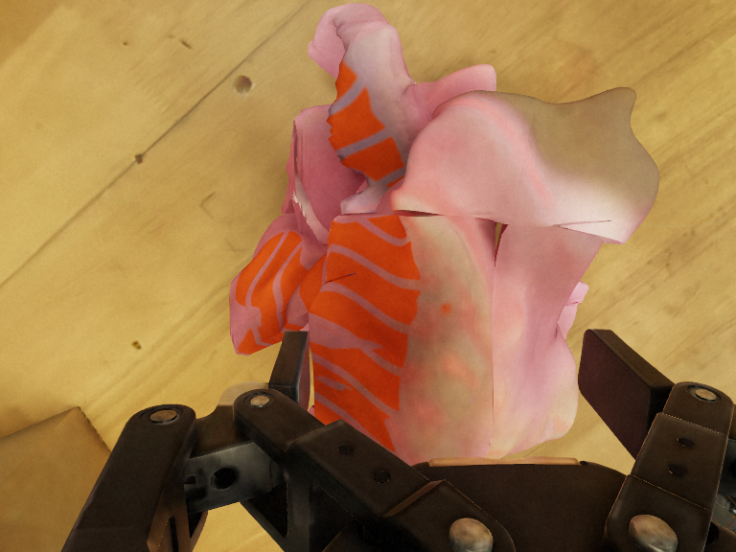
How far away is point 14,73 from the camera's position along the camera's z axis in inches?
10.54

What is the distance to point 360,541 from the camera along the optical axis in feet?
0.258

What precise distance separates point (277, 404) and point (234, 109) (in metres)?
0.210

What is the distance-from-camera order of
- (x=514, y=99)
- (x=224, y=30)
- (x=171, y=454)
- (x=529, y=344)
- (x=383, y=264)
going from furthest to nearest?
(x=224, y=30)
(x=529, y=344)
(x=514, y=99)
(x=383, y=264)
(x=171, y=454)

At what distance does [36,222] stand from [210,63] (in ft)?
0.442

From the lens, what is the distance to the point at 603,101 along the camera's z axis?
0.685 feet

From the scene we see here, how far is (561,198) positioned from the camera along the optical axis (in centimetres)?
20.7

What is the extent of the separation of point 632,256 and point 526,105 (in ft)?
0.511

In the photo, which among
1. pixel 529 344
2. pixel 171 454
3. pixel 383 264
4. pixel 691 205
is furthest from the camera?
pixel 691 205

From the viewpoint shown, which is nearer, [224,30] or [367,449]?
[367,449]

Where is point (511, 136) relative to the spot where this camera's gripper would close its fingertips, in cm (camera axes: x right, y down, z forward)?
(2.9, -7.3, 1.8)

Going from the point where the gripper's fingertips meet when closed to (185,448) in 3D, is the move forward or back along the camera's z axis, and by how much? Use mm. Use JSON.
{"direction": "back", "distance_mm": 73}

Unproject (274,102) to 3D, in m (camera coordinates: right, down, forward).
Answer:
(-0.050, -0.093, 0.276)

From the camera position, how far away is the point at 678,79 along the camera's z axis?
280 mm

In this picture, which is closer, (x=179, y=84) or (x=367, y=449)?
(x=367, y=449)

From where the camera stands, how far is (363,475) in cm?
8.4

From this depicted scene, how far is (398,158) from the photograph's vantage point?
189 millimetres

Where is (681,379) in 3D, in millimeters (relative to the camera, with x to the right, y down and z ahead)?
(207, 68, 339)

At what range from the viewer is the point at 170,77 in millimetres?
271

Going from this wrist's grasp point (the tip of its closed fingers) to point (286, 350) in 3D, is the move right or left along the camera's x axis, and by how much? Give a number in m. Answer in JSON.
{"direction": "left", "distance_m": 0.046}

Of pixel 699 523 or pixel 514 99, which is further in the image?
pixel 514 99

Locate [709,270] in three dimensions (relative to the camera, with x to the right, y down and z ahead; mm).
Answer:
(209, -3, 316)

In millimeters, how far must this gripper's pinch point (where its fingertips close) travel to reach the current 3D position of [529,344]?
84

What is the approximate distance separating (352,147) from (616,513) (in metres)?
0.144

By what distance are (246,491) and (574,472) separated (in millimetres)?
67

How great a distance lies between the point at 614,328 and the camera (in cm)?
32.6

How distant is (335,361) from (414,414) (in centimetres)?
3.7
